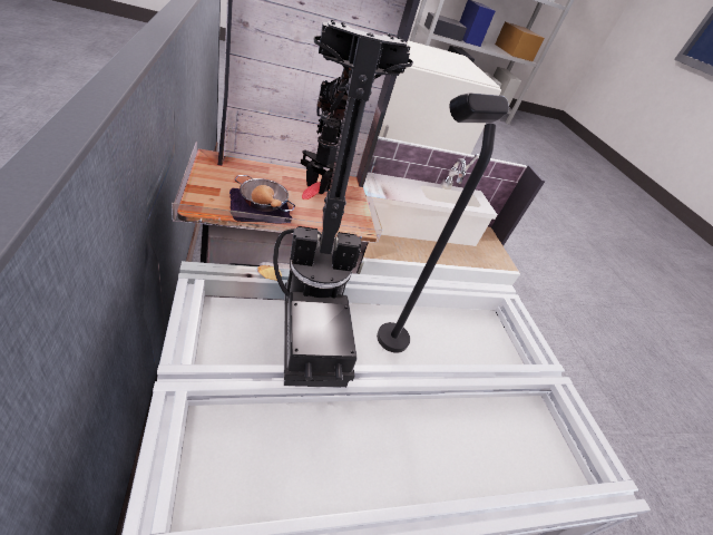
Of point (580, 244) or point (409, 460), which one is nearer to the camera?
point (409, 460)

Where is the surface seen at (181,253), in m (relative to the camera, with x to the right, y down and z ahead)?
(-0.539, -0.043, 1.209)

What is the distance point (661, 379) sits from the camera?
157.4 cm

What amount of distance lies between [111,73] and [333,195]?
418 mm

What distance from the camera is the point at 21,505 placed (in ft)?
1.294

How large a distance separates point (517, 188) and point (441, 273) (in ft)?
1.165

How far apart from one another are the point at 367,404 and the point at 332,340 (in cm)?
13.8

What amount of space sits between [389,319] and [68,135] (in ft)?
1.801

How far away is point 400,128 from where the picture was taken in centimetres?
151.7

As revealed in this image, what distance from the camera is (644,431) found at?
135.3cm

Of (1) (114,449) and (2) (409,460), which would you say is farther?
(1) (114,449)

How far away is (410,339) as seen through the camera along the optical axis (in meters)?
0.717

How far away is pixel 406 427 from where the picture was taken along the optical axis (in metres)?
0.587

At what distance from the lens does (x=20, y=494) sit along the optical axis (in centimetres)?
39.0

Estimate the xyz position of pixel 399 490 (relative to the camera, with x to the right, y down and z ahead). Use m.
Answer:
(0.056, 0.294, 0.517)

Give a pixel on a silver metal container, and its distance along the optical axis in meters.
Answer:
(250,186), 0.802 meters

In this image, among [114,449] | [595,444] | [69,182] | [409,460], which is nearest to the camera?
[69,182]

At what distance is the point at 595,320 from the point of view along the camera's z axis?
5.749 ft
